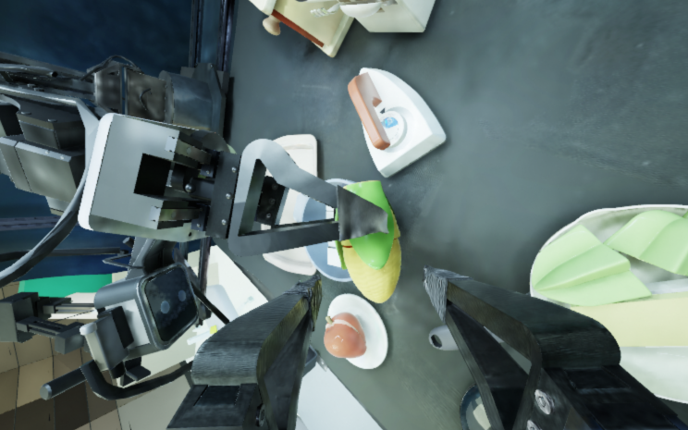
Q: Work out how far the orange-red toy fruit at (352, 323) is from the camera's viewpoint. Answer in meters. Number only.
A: 0.298
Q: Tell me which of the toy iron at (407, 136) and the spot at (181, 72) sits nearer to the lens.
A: toy iron at (407, 136)
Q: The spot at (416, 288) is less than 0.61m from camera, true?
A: yep
